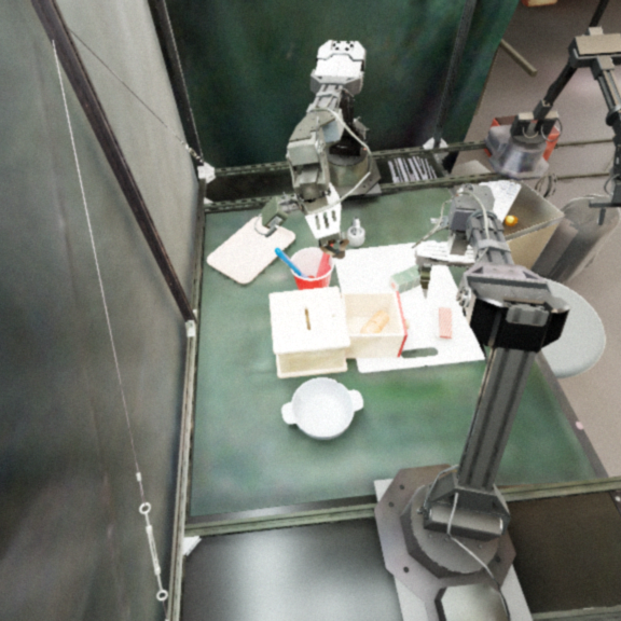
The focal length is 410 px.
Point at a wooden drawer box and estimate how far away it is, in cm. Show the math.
Location: (301, 331)
Endpoints: (305, 290), (314, 375)
Apparent span = √((314 - 305)² + (375 - 290)²) = 85 px
True span ≈ 18.2 cm
Distance = focal length · true span / apparent span = 410 · 18.2 / 85 = 87.8 cm
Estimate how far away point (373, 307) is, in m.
0.913
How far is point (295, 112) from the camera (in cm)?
123.6
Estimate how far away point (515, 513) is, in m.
0.693
